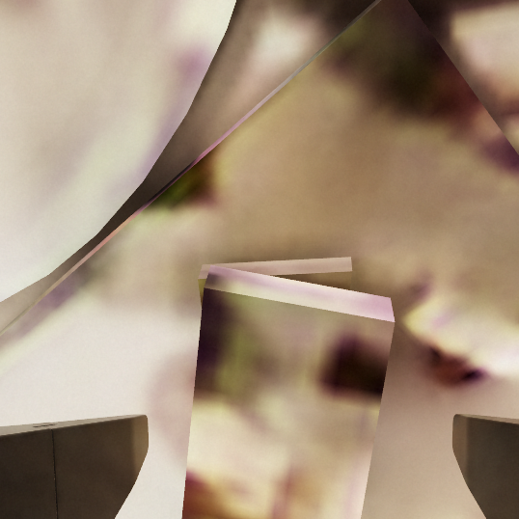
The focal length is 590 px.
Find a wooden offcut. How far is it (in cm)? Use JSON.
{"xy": [270, 389], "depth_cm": 17.3}
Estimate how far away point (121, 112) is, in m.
0.162
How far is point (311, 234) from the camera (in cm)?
18.1
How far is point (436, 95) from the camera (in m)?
0.159
